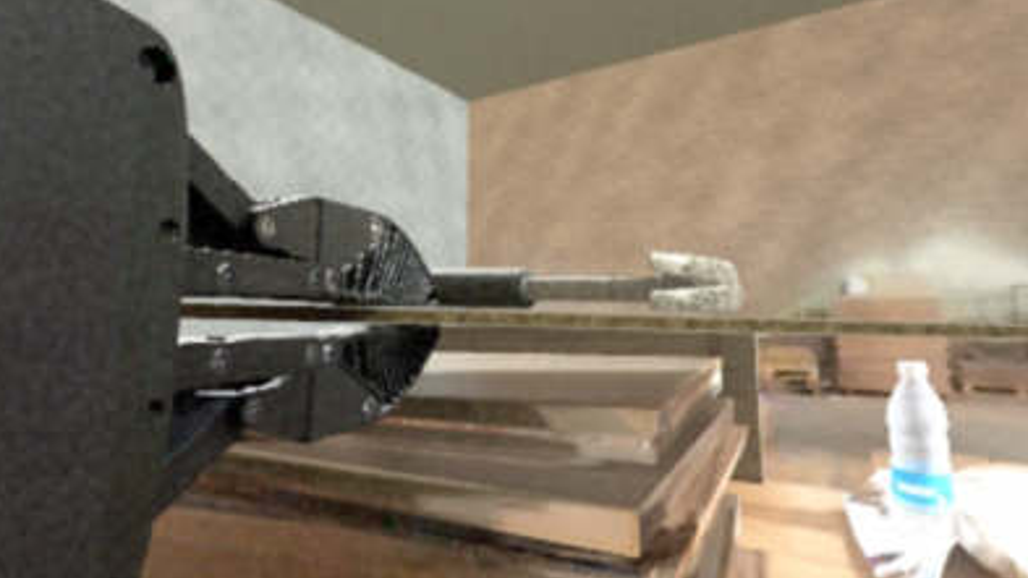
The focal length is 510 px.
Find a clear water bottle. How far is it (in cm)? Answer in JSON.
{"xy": [929, 490], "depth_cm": 60.5}
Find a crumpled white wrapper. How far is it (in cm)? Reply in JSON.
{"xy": [895, 547], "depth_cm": 55.6}
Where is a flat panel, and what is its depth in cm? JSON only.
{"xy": [833, 325], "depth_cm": 15.1}
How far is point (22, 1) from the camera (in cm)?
5.5
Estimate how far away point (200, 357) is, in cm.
9.0
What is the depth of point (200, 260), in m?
0.09
